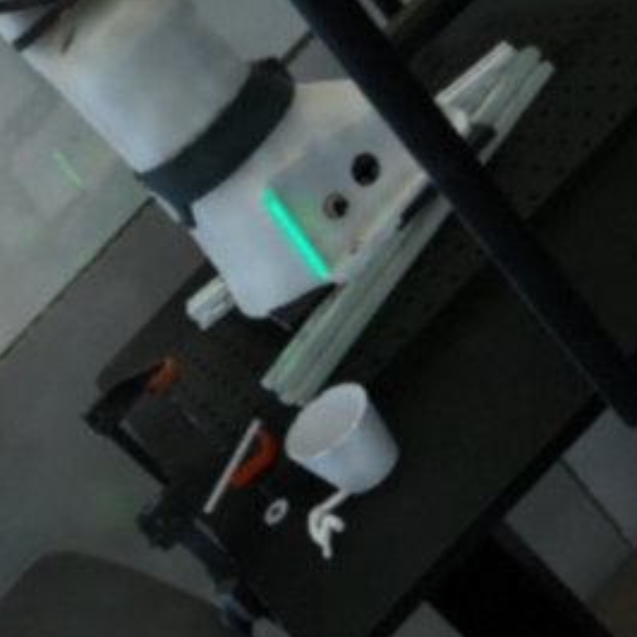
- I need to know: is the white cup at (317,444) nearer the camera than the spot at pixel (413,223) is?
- yes
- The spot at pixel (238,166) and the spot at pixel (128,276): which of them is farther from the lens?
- the spot at pixel (128,276)
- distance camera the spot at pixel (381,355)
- ~70.5 centimetres
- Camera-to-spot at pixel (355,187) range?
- ~77.5 centimetres
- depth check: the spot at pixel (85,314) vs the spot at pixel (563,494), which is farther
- the spot at pixel (563,494)
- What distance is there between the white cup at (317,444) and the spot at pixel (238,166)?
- ~21.0 centimetres
